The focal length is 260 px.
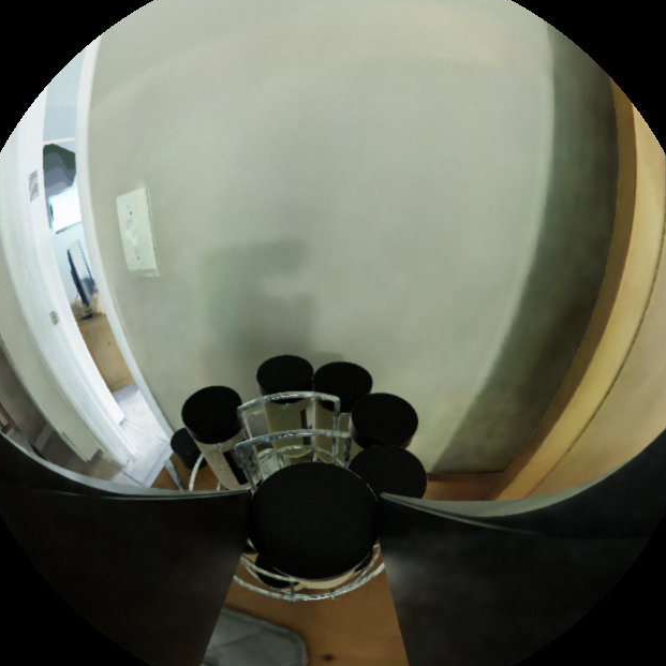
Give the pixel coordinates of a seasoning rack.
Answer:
(242, 462)

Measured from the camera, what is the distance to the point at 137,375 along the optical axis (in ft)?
1.338

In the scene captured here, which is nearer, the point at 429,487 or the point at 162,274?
the point at 162,274

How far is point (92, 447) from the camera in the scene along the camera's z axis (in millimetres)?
969

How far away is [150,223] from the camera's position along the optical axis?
23.7 cm

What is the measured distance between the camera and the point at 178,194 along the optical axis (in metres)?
0.216

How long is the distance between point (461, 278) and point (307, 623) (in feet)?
1.340

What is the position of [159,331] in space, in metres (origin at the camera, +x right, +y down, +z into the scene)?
(-0.259, -0.002, 0.330)

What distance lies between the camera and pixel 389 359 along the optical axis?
272mm

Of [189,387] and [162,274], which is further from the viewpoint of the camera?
[189,387]

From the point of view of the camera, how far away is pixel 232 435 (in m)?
0.152

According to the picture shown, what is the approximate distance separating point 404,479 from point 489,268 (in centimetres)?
18.7

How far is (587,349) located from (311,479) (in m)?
0.210

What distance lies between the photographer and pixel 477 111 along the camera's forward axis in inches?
5.15

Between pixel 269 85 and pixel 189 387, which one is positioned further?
pixel 189 387

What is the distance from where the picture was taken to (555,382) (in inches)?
9.51

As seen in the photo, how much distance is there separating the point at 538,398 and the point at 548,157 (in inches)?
11.05

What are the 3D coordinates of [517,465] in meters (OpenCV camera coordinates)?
(0.187, 0.135, 0.194)
